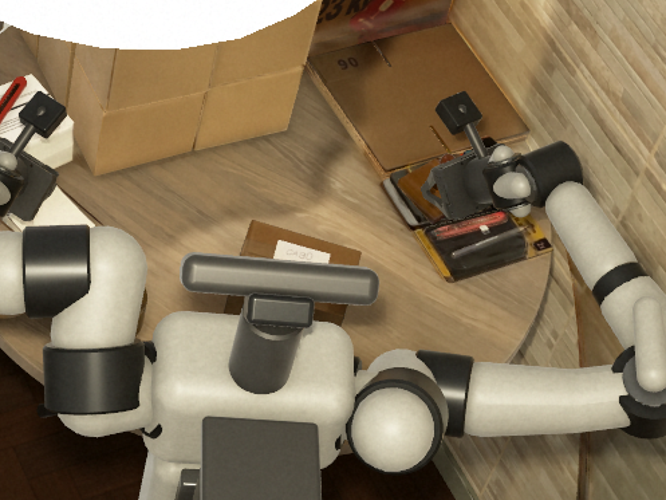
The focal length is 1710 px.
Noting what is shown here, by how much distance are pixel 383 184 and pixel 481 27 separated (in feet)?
1.07

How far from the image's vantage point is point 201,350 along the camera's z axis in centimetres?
164.1

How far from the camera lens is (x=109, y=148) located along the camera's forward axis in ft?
7.63

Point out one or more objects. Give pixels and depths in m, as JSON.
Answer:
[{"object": "red utility knife", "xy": [12, 94], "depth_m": 2.315}, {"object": "box", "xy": [110, 149], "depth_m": 2.329}]

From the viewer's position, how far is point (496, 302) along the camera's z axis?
2358 mm

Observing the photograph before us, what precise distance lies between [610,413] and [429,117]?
841 mm

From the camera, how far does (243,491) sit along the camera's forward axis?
1.55 m

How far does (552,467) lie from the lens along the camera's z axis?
2.74m

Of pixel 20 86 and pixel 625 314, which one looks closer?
pixel 625 314

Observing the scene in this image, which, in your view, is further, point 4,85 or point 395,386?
point 4,85

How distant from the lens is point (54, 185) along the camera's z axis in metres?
2.13

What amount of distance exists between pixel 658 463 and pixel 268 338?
108.1cm

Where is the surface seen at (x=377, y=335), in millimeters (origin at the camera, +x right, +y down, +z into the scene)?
(59, 114, 2282)

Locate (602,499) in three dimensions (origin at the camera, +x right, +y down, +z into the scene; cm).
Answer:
(41.7, 38.6, 263.2)

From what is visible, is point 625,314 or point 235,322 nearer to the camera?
point 235,322

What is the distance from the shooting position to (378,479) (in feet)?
10.00

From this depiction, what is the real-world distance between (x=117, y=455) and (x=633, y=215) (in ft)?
3.53

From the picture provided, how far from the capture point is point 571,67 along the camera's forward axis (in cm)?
241.3
